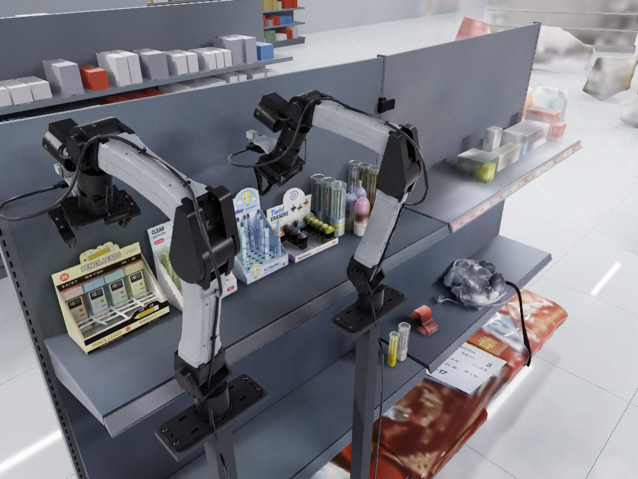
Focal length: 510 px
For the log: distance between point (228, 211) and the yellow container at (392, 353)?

Close to 139 cm.

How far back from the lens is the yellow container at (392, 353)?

About 200 cm.

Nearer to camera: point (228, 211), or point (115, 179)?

Point (228, 211) is in front.

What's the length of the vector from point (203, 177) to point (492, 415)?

roughly 193 cm

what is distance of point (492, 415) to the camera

It's 250 cm away.

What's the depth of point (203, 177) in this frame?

It's roughly 134 cm from the lens.

